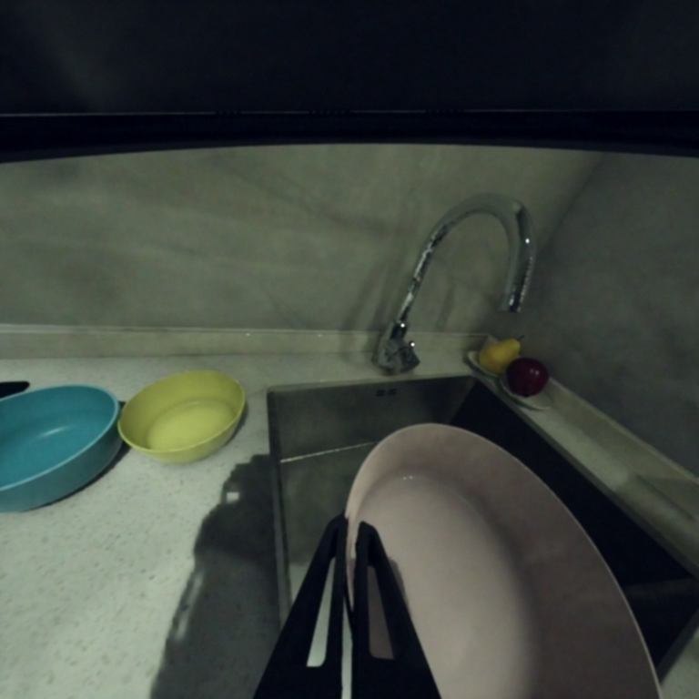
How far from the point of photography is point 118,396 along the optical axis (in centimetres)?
30.1

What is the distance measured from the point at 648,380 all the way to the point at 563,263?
0.880 ft

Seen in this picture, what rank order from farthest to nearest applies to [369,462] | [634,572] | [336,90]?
[634,572], [369,462], [336,90]

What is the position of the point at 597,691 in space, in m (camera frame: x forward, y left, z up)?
(0.082, -0.091, -0.125)

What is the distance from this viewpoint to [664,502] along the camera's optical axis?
35.5 centimetres

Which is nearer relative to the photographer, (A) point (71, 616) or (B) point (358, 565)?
(B) point (358, 565)

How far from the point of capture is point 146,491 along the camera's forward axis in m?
0.226

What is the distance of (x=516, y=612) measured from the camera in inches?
4.49

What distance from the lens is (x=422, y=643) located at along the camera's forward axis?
101 millimetres

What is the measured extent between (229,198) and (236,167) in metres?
0.037

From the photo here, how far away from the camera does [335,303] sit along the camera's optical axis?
0.437 metres

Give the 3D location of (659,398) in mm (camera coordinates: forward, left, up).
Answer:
(379, -521, -82)

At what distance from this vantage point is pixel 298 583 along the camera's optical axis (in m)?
0.340

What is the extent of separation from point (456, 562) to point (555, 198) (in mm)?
649

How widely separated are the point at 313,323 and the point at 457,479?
1.174 feet

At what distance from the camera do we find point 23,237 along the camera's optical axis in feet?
0.846

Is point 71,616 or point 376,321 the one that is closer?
point 71,616
